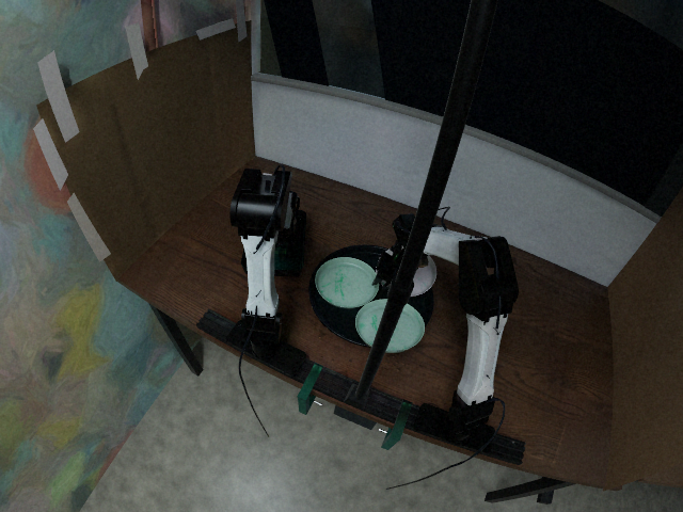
> What's the distance to the round plate at (x=349, y=273) from the camera position? Roughly is fine. Write numbers in words.
one hundred three centimetres
> distance from camera to point (x=239, y=460)? Roughly is fine. Write numbers in words.
one hundred twenty-four centimetres
> How much further from the lens than point (x=423, y=194) is point (x=352, y=482)? Roughly is fine. Write numbers in words.
eighty-nine centimetres
> Does point (x=443, y=100) sit beyond the 170 centimetres mark from the camera? (yes/no)
no
> What margin of depth does point (x=192, y=304) have over point (x=469, y=401)? Roughly is fine. Write numbers in words.
thirty-one centimetres
